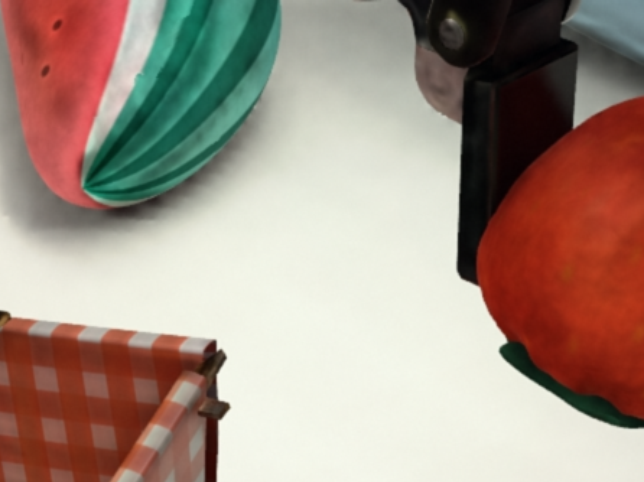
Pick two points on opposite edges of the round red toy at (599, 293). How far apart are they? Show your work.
Physical size ≈ 4.8 cm
Edges: (599, 112), (599, 419)
Size in pixels = 419 - 112 = 307 px
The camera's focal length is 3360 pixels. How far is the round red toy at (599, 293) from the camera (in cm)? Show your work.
Distance = focal length * physical size / size in pixels = 3360 * 4.8 / 307 = 52.5 cm
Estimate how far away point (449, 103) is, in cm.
53.1
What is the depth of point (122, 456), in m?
0.607
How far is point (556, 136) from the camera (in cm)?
53.7
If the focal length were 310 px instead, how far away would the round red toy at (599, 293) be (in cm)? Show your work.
Distance = focal length * physical size / size in pixels = 310 * 4.8 / 307 = 4.8 cm
